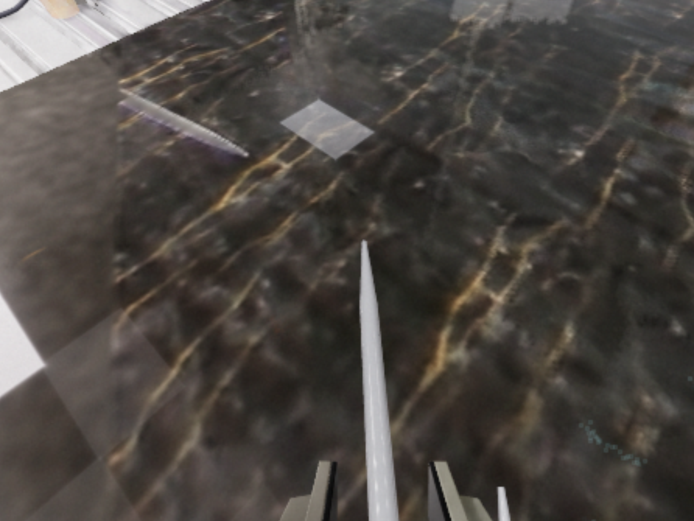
1. How much further from the lens than the surface at [108, 123] is the small translucent orange cylinder at [58, 3]?
1. 5 inches 2. 2 inches 3. 3 inches 4. 8 inches
3
2. Give the depth of the surface at [19, 81] relative to the camera.
1. 7 inches 2. 12 inches
2
3. Is distance camera to the surface at [576, 81] smaller than 6 inches?
1. Yes 2. No
2
4. Compare the surface at [638, 266] with the surface at [623, 41]: which one is closer to the camera?
1. the surface at [638, 266] 2. the surface at [623, 41]
1
